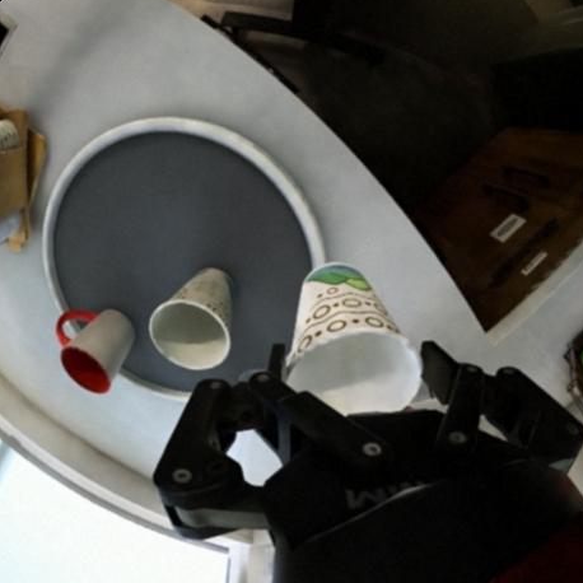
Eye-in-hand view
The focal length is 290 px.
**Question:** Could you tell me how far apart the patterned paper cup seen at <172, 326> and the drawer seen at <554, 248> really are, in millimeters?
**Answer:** It comes to 726 millimeters.

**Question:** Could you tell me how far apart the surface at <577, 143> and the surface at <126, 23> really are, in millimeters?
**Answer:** It comes to 1118 millimeters.

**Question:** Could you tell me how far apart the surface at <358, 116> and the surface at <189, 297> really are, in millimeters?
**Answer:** It comes to 1083 millimeters.

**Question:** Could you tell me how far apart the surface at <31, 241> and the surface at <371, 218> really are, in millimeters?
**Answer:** It comes to 570 millimeters.

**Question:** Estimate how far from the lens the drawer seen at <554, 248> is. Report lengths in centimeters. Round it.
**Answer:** Maybe 44 centimeters.

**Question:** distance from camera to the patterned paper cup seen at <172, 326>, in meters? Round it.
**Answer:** The camera is 0.33 meters from the patterned paper cup seen at <172, 326>.

